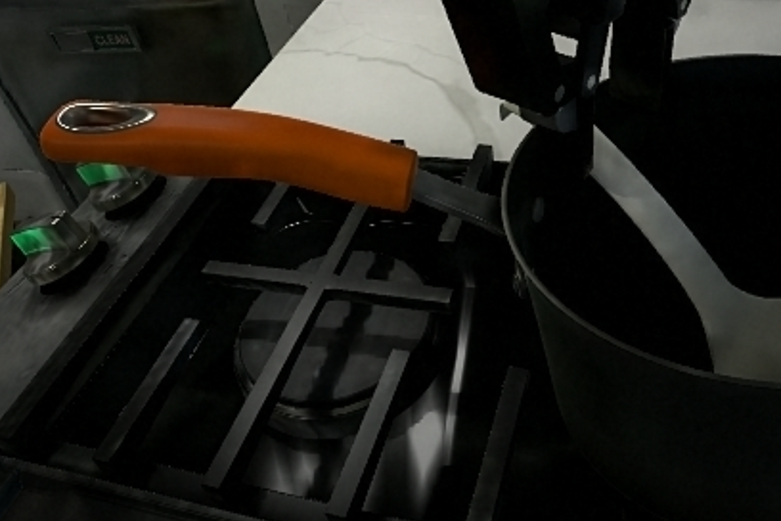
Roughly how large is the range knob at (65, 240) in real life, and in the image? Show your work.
True size ≈ 5.2 cm
Opposite edges: (25, 255), (98, 229)
Apparent size = sqrt((98 - 25)^2 + (255 - 229)^2) = 77 px
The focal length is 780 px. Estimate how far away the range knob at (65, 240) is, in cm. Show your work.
Distance from the camera = focal length * true size / apparent size = 780 * 5.2 / 77 = 52.7 cm
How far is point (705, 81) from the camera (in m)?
0.333
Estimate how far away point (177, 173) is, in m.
0.288
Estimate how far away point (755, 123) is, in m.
0.338
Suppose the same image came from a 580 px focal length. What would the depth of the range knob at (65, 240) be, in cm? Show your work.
Distance from the camera = focal length * true size / apparent size = 580 * 5.2 / 77 = 39.2 cm
